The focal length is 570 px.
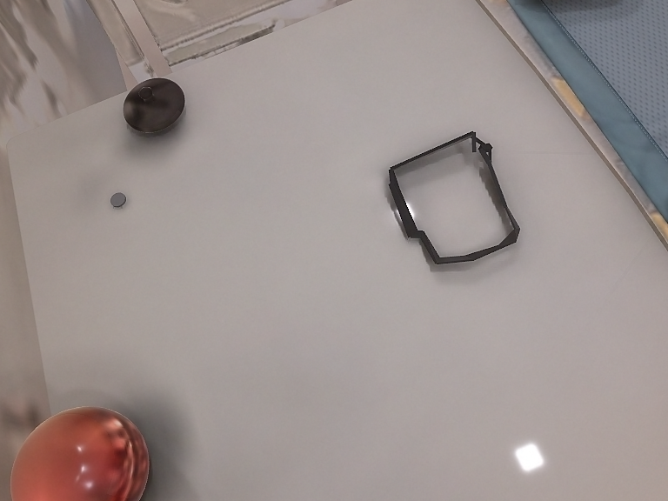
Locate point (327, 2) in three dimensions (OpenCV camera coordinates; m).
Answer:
(-0.010, -0.368, 0.842)

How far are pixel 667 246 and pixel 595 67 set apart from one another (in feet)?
0.716

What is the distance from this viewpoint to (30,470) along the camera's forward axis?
46.1cm

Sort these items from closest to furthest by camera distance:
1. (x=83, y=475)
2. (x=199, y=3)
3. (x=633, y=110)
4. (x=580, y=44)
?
1. (x=83, y=475)
2. (x=633, y=110)
3. (x=580, y=44)
4. (x=199, y=3)

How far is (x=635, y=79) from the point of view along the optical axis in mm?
620

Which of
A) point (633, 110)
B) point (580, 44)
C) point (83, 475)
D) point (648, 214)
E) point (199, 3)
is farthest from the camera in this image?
point (199, 3)

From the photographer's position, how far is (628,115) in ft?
1.977

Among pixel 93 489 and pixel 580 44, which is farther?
pixel 580 44

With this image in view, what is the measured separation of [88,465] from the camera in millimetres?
462

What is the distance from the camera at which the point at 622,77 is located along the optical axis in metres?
0.623

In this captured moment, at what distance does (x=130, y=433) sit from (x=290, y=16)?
622 millimetres

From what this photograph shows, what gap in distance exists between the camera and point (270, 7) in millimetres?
820

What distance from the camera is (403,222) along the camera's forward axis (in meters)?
0.589

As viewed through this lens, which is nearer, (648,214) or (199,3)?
(648,214)

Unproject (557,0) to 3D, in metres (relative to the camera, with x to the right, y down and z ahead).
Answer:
(0.266, -0.298, 0.676)

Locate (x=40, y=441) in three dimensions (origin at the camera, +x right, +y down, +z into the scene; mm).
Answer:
(-245, 159, 474)

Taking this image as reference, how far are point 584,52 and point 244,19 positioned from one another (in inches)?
18.22

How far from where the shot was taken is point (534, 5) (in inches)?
26.60

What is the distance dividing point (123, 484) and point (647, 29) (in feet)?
2.343

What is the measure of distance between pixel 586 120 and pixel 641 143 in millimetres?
60

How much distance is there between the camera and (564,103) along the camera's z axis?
0.624m

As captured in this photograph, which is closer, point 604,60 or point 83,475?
point 83,475

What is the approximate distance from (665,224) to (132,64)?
0.705 meters
